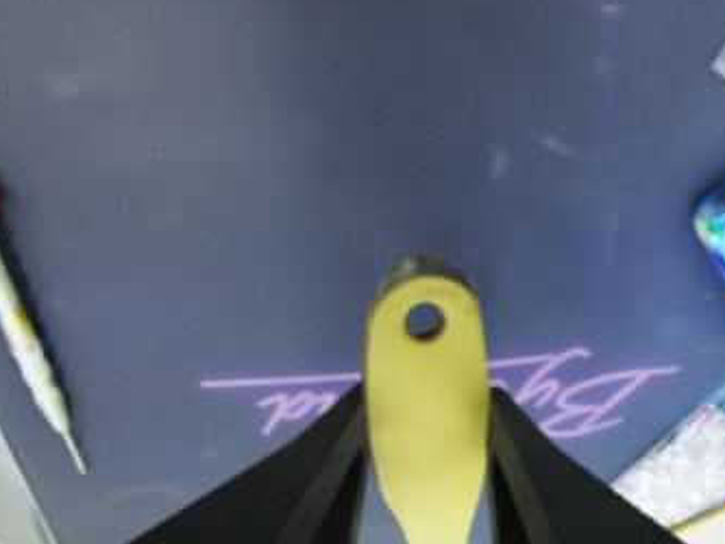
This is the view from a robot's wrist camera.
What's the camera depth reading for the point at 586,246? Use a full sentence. The camera sees the point at 586,246 at a depth of 14.2 cm.
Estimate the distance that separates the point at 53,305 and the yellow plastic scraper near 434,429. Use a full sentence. Measured point to point, the point at 53,305 and the yellow plastic scraper near 434,429 are 14.4 cm apart.
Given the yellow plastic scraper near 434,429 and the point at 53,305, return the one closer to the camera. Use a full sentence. When the yellow plastic scraper near 434,429 and the point at 53,305 are compared by distance to the camera, the closer is the yellow plastic scraper near 434,429.
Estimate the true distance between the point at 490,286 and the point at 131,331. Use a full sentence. A straight line from the point at 490,286 to the point at 131,331 would be 12.6 cm long.
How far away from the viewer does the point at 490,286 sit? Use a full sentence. The point at 490,286 appears at a camera distance of 15.3 cm.
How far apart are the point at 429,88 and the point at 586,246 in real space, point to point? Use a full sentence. The 3D distance between the point at 429,88 and the point at 586,246 comes to 6.6 cm.
